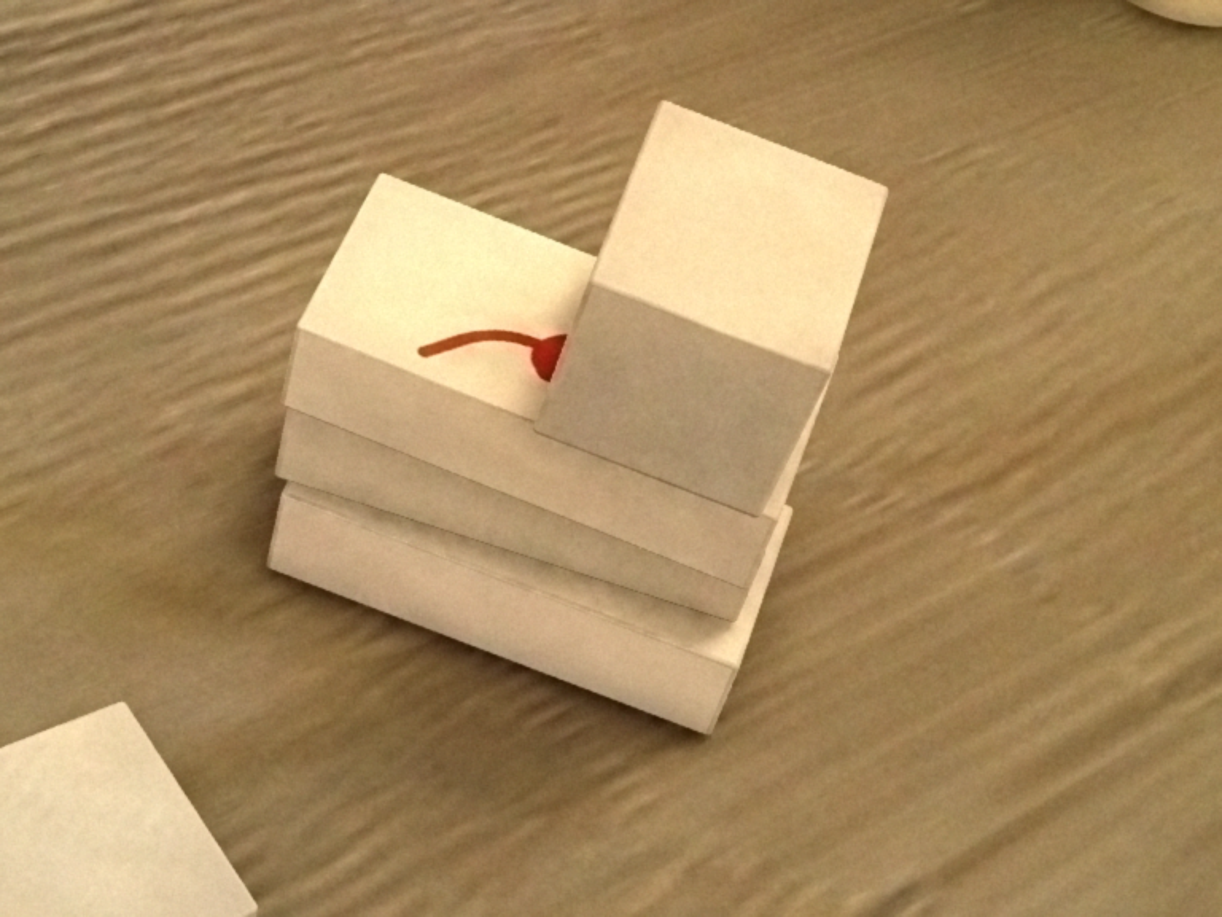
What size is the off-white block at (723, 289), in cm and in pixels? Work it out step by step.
Actual size ~ 4.1 cm
Endpoints: (651, 477), (780, 144)
Size in the image = sqrt((780 - 651)**2 + (477 - 144)**2) = 357 px
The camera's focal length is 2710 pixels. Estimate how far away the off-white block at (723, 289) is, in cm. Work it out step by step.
Distance = focal length * actual size / size in the image = 2710 * 4.1 / 357 = 31.1 cm
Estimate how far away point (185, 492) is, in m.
0.355
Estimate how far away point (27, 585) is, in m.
0.339
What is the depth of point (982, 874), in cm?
34.2
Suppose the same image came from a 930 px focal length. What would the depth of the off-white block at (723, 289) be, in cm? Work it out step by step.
Distance = focal length * actual size / size in the image = 930 * 4.1 / 357 = 10.7 cm
